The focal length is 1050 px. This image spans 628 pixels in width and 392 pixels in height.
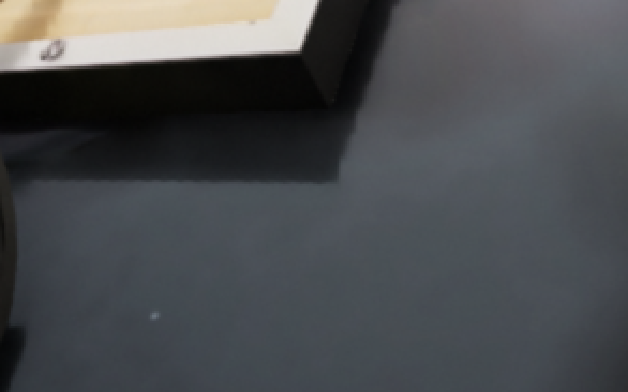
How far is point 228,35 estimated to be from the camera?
18.41 inches

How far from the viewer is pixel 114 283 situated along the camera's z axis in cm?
45.5

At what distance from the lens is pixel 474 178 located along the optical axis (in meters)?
0.421

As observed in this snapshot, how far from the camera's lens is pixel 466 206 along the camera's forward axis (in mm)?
414

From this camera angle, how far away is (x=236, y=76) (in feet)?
1.538

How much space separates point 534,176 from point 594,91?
46 mm

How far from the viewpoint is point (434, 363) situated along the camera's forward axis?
1.238 ft

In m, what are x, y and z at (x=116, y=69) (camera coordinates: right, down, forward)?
(-0.093, -0.060, 0.490)

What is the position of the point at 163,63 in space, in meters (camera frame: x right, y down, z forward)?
(-0.069, -0.061, 0.476)

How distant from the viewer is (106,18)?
1.704ft

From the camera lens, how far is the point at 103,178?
50.1cm

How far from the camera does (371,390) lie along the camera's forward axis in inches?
14.92

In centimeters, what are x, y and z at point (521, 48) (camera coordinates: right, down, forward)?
(8.7, -6.3, 45.5)

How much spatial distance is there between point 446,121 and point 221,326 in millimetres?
126

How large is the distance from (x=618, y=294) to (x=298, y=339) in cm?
11.4
